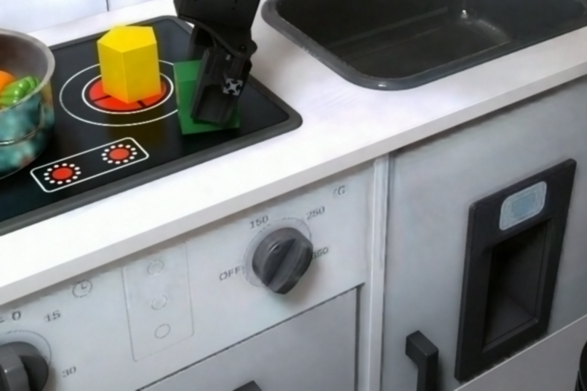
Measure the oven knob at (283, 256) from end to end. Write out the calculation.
Physical size ≈ 4.0 cm
Opposite edges: (260, 280), (304, 236)
Size in the image = √((304 - 260)² + (280 - 236)²) = 62 px
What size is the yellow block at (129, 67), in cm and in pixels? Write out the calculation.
Physical size ≈ 5.2 cm
Opposite edges: (124, 26), (134, 101)
Size in the image = √((134 - 124)² + (101 - 26)²) = 76 px
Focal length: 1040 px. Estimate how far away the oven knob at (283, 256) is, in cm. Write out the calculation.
Depth = focal length × physical size / size in the image = 1040 × 4.0 / 62 = 67.1 cm
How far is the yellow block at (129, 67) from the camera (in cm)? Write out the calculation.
Depth = focal length × physical size / size in the image = 1040 × 5.2 / 76 = 71.2 cm
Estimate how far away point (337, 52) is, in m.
0.887
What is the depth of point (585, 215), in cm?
89.4
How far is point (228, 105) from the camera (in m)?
0.650
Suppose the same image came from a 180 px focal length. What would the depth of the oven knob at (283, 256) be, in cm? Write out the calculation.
Depth = focal length × physical size / size in the image = 180 × 4.0 / 62 = 11.6 cm
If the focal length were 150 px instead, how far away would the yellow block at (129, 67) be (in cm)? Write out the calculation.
Depth = focal length × physical size / size in the image = 150 × 5.2 / 76 = 10.3 cm
